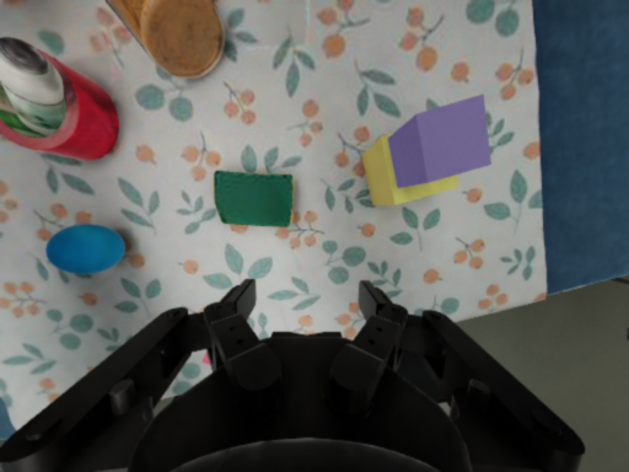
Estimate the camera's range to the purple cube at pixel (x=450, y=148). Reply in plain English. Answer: Relative to the camera, the purple cube at pixel (x=450, y=148) sits at a depth of 0.138 meters.
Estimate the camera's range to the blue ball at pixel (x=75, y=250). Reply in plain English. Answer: Relative to the camera, the blue ball at pixel (x=75, y=250) sits at a depth of 0.207 meters.
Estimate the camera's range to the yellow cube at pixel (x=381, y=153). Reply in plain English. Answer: Relative to the camera, the yellow cube at pixel (x=381, y=153) sits at a depth of 0.192 meters.
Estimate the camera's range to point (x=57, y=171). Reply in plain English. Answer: Relative to the camera, point (x=57, y=171) sits at a depth of 0.244 meters.
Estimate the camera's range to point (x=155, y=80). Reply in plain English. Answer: Relative to the camera, point (x=155, y=80) sits at a depth of 0.231 meters.
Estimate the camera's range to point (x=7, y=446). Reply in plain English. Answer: Relative to the camera, point (x=7, y=446) sits at a depth of 0.041 meters.
